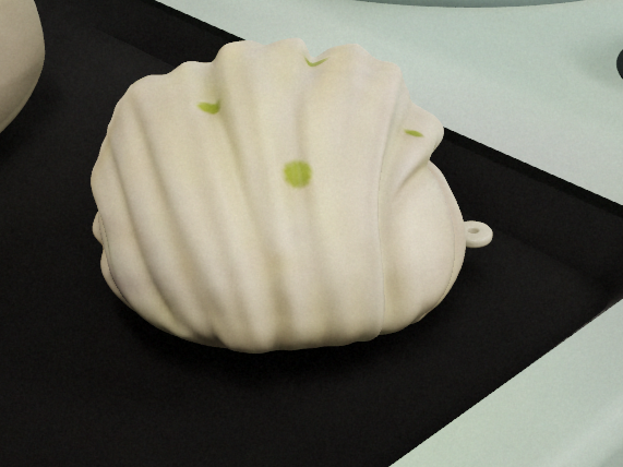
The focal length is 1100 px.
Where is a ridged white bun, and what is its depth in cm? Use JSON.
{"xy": [283, 180], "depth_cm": 13.7}
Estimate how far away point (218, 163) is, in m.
0.138
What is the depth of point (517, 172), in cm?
19.2
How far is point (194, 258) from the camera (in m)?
0.135
